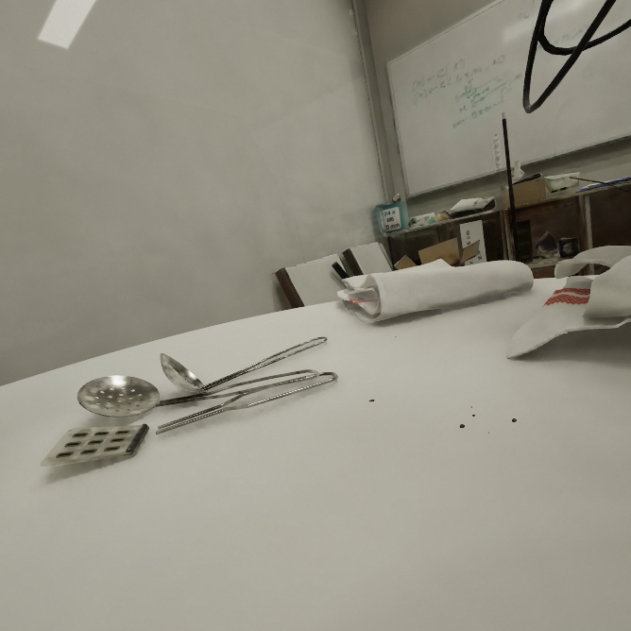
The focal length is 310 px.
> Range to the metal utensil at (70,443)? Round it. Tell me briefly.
Close to 15 cm.
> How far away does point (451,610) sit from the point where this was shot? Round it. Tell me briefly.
I'd estimate 7 cm.
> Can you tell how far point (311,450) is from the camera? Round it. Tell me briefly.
Somewhere near 13 cm.
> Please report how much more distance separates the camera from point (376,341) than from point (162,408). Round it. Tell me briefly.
It's 4 cm deeper.
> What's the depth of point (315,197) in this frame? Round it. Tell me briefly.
About 137 cm.
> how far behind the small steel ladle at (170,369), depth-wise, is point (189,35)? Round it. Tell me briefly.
I'd say 67 cm.
